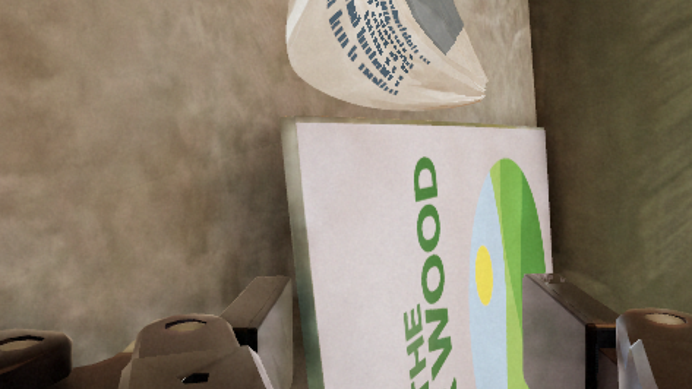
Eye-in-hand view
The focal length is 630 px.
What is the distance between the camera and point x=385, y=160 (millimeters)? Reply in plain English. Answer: That's 155 mm.
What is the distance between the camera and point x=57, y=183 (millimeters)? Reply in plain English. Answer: That's 103 mm.
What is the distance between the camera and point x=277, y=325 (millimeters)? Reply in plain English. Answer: That's 105 mm.
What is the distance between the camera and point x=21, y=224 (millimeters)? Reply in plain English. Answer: That's 99 mm.
